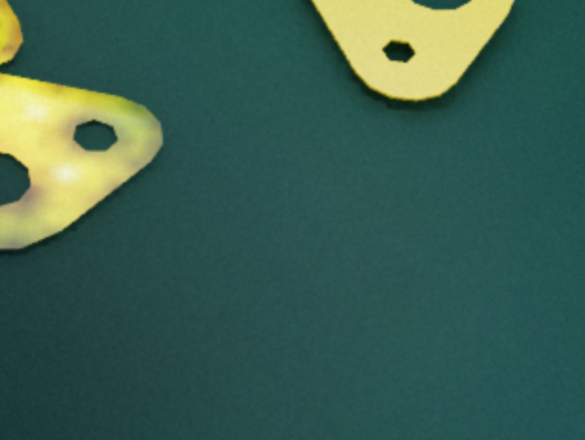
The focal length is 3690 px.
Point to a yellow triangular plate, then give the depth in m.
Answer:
(438, 40), 0.376 m

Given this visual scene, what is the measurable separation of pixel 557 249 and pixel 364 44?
3.1 centimetres

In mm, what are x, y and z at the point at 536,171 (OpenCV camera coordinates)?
(24, -5, 367)

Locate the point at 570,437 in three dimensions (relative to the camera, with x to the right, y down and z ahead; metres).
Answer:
(0.026, 0.020, 0.344)

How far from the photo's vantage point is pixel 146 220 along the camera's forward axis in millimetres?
357

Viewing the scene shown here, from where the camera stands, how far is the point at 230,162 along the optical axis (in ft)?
1.19

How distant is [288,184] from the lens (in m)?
0.36

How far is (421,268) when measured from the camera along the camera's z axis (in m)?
0.36

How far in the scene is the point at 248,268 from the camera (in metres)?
0.35

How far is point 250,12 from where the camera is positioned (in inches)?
14.89

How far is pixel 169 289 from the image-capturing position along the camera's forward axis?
351 mm

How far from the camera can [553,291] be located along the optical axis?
356 millimetres
